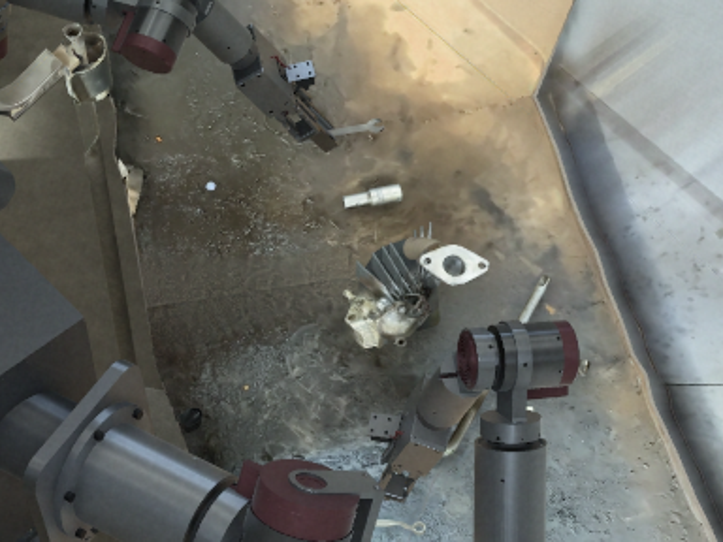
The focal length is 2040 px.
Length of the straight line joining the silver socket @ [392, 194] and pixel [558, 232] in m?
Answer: 0.2
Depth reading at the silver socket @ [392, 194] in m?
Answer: 2.6
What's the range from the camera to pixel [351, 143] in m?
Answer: 2.7
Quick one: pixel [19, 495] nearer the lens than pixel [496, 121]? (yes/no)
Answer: yes
